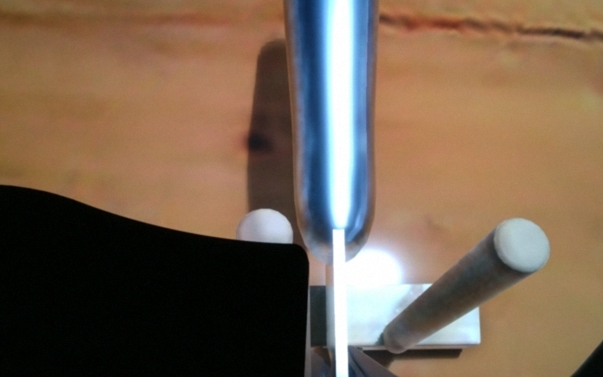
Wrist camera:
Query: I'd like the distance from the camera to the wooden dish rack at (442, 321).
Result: approx. 126 mm
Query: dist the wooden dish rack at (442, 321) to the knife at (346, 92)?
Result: approx. 58 mm
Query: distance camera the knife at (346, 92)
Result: approx. 109 mm
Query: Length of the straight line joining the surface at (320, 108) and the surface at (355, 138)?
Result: approx. 9 mm
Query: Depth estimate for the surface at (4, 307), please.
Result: approx. 21 mm
